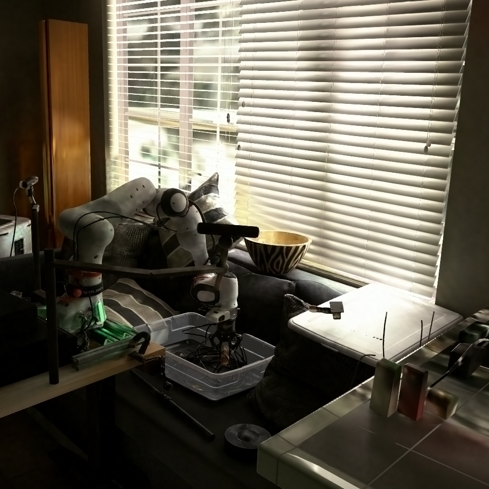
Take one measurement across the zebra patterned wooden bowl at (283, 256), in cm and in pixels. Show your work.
Physical span ≈ 26.0 cm
Edges: (248, 252), (306, 252)
Apparent span = 306 - 248 = 58 px
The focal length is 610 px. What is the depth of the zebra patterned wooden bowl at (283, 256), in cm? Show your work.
Distance = focal length × physical span / apparent span = 610 × 26.0 / 58 = 273.4 cm
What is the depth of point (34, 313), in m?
1.863
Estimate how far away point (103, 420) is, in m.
2.271
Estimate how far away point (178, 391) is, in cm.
234.8
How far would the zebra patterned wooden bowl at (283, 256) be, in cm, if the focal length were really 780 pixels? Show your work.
Distance = focal length × physical span / apparent span = 780 × 26.0 / 58 = 349.7 cm
